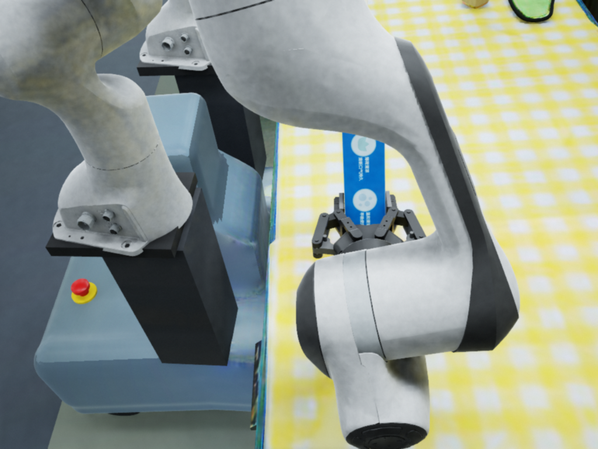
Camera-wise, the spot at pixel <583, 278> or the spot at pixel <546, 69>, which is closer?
The spot at pixel <583, 278>.
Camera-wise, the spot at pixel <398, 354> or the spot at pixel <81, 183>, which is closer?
The spot at pixel <398, 354>.
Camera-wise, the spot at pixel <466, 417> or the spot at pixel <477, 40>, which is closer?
The spot at pixel <466, 417>.
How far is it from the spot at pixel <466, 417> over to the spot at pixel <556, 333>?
6.7 inches.
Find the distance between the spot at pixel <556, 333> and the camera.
27.8 inches.
